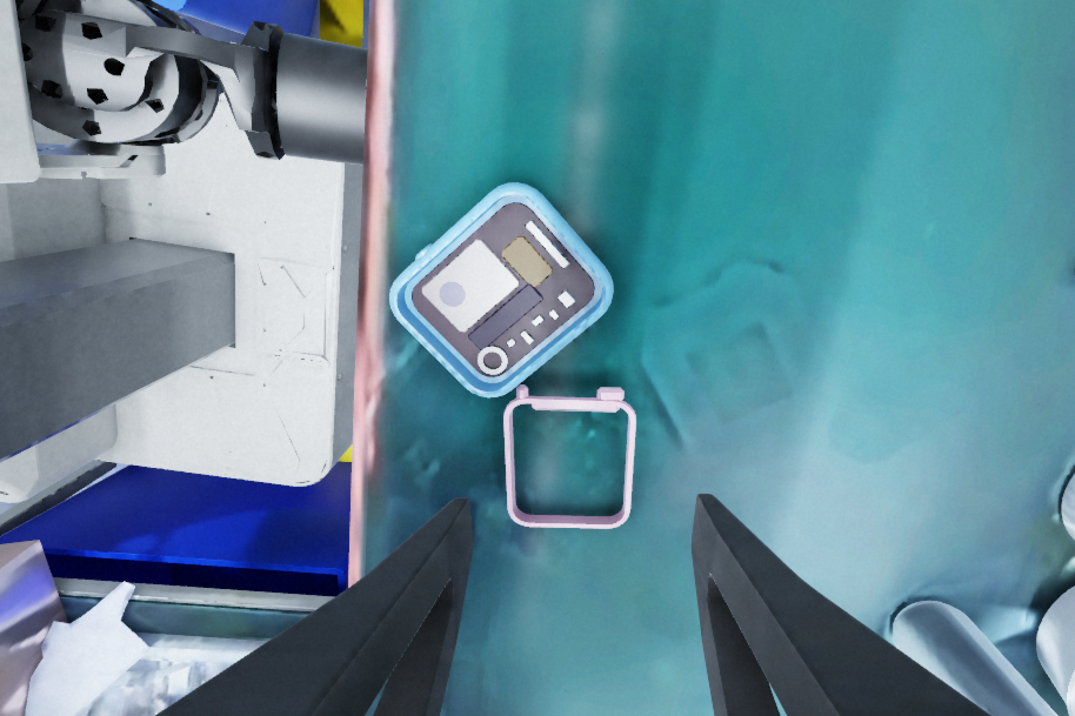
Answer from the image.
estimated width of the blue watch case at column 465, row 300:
46 mm
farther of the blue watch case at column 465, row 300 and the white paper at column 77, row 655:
the white paper
